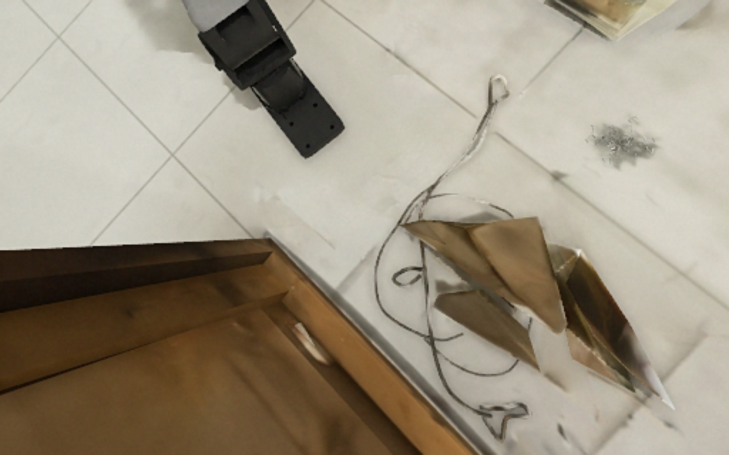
**Question:** Report the point-to-point distance between the point at column 325, row 141 and the grey wire located at column 425, row 201. Report lengths in mm.
**Answer:** 151 millimetres

**Question:** How far off is the grey wire located at column 425, row 201 from whoever took this picture (mm)?
**Answer:** 473 millimetres

**Question:** Next: the point at column 325, row 141 or the point at column 610, row 371, which is closer to the camera?
**Answer:** The point at column 610, row 371

**Question:** Tell me the distance between the camera and the point at column 235, row 378. Report lengths in mm.
**Answer:** 307 millimetres

**Question:** Give me the depth of the point at column 338, row 363. Report lengths in mm.
**Answer:** 427 millimetres

